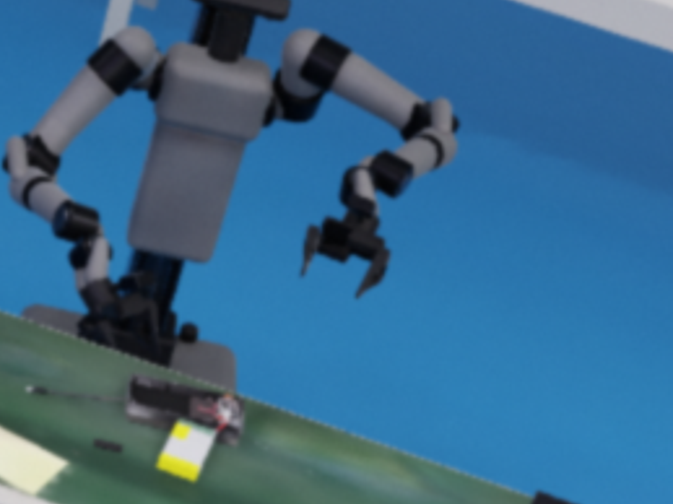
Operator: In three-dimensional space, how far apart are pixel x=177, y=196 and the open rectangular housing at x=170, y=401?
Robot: Around 2.9 feet.
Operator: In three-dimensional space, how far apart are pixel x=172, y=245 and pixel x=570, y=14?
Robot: Around 6.3 feet.
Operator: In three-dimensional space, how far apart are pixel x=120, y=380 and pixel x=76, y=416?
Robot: Around 0.4 feet.
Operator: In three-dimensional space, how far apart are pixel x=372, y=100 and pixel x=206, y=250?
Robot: Around 1.5 feet.
